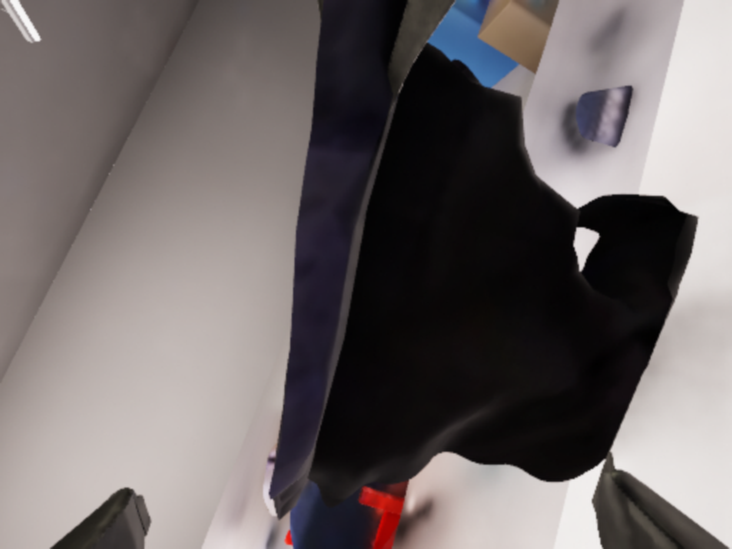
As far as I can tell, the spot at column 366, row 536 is 149.8 centimeters from the camera.
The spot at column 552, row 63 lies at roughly 103.2 centimeters from the camera.
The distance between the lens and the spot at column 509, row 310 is 32.4 centimeters.
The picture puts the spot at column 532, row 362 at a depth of 33.6 centimeters.
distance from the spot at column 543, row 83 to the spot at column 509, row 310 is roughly 88.4 centimeters
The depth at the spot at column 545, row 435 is 38.7 centimeters.
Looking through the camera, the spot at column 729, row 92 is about 50.8 centimeters away.
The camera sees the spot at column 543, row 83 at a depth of 102.2 centimeters.
